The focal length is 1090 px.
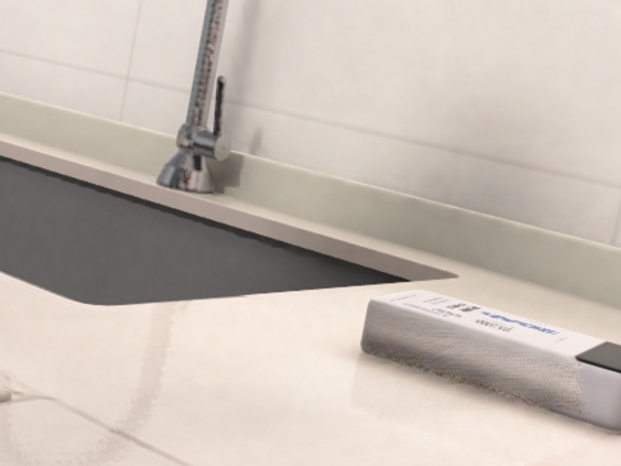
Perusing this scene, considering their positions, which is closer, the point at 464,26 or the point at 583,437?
the point at 583,437

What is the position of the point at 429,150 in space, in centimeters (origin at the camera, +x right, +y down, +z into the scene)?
(11.0, -7.7, 100.4)

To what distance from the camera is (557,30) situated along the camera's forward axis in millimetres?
926

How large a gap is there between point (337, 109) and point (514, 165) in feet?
0.658

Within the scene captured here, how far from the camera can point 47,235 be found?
3.981 feet

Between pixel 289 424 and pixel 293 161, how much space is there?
678 mm

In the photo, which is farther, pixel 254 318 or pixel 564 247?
pixel 564 247

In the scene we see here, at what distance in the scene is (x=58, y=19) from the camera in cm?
131.3

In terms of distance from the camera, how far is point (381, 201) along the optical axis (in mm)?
1017

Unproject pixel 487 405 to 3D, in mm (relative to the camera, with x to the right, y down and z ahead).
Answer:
(84, 82, 517)

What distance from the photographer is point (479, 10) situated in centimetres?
97.2

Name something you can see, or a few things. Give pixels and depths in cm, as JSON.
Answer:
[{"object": "white power bank", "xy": [578, 386], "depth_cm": 51.3}]

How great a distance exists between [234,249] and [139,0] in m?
0.350

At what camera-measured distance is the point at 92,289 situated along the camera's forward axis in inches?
46.09

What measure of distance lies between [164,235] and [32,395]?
69.1 cm

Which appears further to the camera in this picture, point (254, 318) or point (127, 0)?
point (127, 0)

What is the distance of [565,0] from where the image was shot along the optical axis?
921mm

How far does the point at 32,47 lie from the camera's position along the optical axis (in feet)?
4.397
